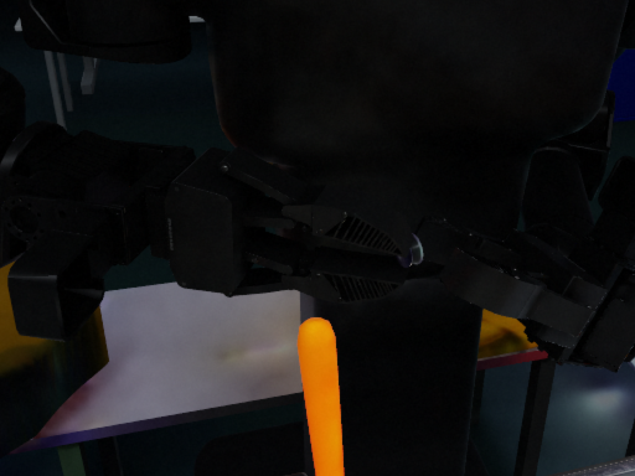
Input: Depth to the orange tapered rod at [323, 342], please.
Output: ~225 mm.
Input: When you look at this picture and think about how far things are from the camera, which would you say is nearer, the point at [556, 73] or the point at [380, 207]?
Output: The point at [380, 207].
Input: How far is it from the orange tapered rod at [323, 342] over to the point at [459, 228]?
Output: ~330 mm.
